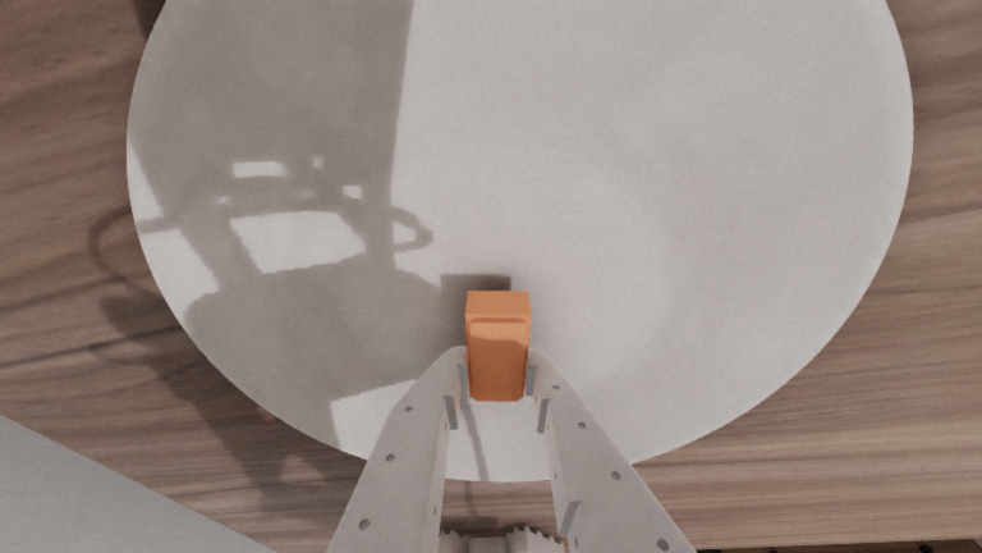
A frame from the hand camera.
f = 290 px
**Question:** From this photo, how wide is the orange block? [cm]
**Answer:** about 1.6 centimetres

